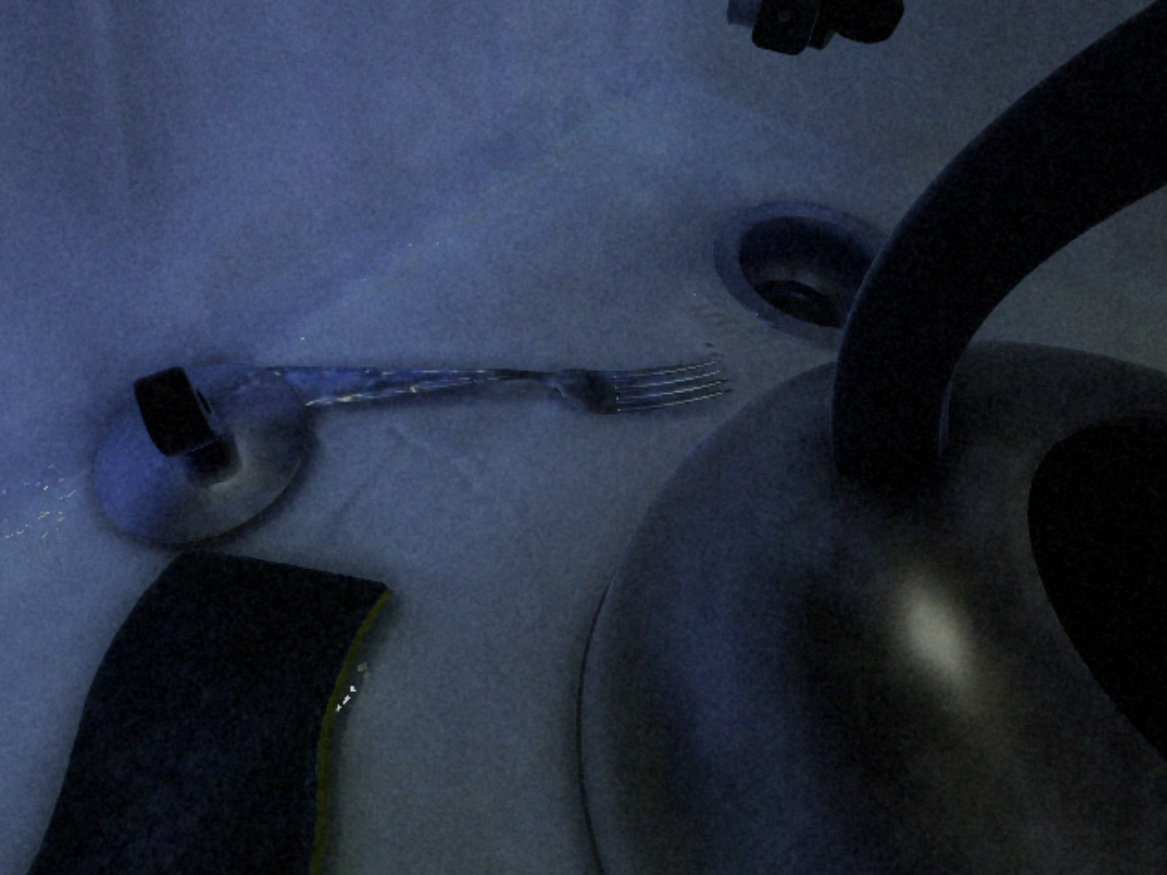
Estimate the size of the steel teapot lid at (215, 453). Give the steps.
Physical size ≈ 7.5 cm
Opposite edges: (95, 453), (304, 453)
Size in pixels = 304 − 95 = 209 px
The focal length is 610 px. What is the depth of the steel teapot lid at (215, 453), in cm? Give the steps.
Distance from the camera = focal length × physical size / size in pixels = 610 × 7.5 / 209 = 21.9 cm
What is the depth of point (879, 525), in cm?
10.5
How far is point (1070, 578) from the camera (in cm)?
21.7
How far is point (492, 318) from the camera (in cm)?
29.4
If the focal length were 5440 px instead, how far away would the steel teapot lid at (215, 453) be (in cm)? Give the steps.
Distance from the camera = focal length × physical size / size in pixels = 5440 × 7.5 / 209 = 195.2 cm
